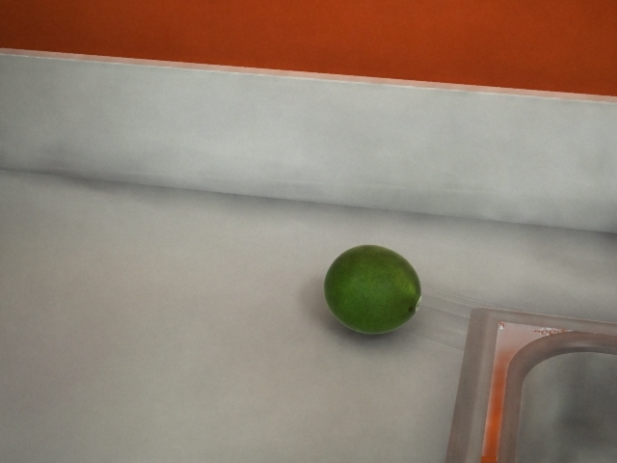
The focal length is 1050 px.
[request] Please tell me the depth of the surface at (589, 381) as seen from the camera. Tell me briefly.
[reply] About 68.7 centimetres from the camera.
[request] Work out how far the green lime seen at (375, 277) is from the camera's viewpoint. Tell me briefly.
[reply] It's 64.8 centimetres away.
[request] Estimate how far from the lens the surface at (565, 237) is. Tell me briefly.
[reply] That's 78.8 centimetres.
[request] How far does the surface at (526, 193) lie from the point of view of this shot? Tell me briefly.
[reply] I'd say 79.4 centimetres.
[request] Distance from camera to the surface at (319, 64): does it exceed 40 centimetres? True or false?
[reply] True.
